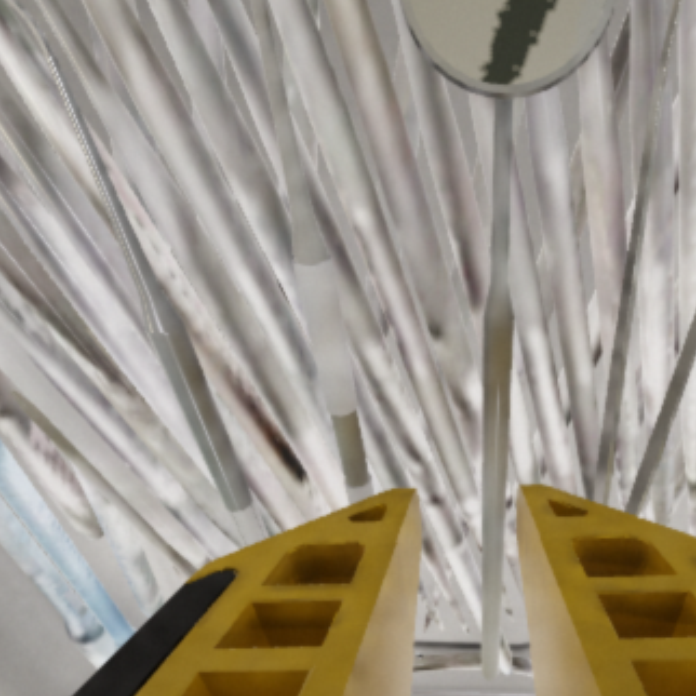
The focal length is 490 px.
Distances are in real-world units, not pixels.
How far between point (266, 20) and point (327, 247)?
0.089 ft

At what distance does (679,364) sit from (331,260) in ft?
0.19

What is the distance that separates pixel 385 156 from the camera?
6.7 cm

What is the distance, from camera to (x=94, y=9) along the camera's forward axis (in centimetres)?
6.8

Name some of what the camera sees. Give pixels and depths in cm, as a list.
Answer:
- thin steel instrument (407,197): 6.9 cm

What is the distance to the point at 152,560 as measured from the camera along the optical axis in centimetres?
14.6

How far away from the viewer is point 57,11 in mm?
71

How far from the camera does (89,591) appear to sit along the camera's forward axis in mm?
148

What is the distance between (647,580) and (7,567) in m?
0.16

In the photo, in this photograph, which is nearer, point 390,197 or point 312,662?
point 312,662

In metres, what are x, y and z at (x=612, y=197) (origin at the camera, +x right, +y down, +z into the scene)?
(0.037, -0.021, 0.062)

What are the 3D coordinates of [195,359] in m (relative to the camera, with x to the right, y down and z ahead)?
(-0.022, 0.003, 0.090)

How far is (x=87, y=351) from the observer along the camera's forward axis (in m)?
0.10

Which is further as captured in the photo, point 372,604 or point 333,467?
point 333,467

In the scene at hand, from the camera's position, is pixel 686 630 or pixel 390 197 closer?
pixel 686 630

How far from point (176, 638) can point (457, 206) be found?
0.06m

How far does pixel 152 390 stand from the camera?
98 mm

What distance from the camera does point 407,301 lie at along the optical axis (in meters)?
0.08
